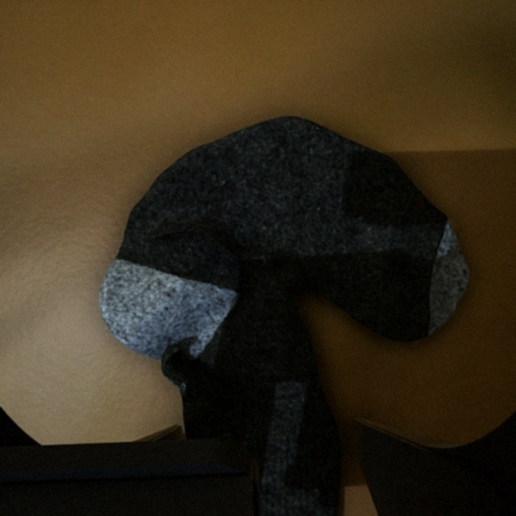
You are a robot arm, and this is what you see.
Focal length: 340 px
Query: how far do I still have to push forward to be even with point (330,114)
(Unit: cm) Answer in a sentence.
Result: The gripper's remaining advance to be level with point (330,114) is 6.1 cm.
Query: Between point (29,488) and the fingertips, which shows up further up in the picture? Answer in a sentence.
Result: In the picture, the fingertips appear further up.
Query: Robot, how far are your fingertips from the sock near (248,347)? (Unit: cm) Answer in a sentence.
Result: The separation between the fingertips and the sock near (248,347) measures 3.9 cm.
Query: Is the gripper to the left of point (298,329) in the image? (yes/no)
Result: yes
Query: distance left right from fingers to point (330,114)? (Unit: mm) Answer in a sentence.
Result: The lateral offset of point (330,114) from the gripper fingertips is 30 mm right.
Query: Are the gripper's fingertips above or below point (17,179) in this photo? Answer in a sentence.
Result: In the photo, the gripper's fingertips are below point (17,179).
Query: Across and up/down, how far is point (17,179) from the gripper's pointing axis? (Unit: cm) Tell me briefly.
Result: Move the gripper 11.2 cm left and 10.0 cm up.
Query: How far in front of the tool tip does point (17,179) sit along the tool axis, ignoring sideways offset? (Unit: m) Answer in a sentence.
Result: The fingertips would draw even with point (17,179) after a forward move of 0.050 m.
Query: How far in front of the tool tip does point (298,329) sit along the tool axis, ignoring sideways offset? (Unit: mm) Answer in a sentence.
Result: To be level with point (298,329), the gripper must still advance 13 mm.
